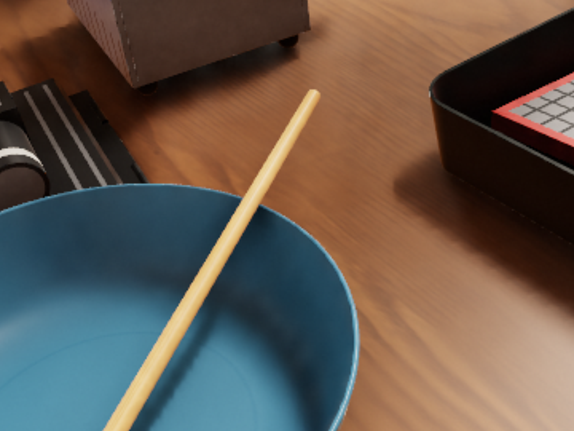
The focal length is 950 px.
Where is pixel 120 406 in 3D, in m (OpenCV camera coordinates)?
(-0.059, 0.068, 0.338)

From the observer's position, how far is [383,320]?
1.322 ft

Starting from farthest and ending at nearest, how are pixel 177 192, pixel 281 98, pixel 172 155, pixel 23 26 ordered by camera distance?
pixel 23 26 > pixel 281 98 > pixel 172 155 > pixel 177 192

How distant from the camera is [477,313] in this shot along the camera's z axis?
39.9cm

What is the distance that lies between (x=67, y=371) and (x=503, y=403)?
178mm

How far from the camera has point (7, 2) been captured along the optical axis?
2.303ft

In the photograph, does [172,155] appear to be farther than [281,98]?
No

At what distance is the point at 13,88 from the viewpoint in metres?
0.600

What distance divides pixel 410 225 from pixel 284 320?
0.092 meters

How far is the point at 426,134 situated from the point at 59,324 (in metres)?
0.216

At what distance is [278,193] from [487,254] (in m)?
0.114

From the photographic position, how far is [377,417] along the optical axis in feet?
1.188

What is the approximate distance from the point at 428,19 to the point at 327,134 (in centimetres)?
14.0

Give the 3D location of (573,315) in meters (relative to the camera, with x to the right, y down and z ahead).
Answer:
(0.120, 0.042, 0.392)

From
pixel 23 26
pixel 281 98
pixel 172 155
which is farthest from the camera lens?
pixel 23 26

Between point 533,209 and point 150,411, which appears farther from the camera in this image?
point 533,209

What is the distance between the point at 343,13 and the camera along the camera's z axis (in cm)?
63.0

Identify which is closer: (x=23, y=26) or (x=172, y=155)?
(x=172, y=155)

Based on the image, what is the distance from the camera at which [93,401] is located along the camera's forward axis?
382 mm

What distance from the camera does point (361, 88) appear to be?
0.553m

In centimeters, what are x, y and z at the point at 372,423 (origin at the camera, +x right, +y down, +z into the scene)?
(3.3, 8.0, 36.0)

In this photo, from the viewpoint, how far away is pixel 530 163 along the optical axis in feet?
1.348

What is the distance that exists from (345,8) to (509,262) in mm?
273
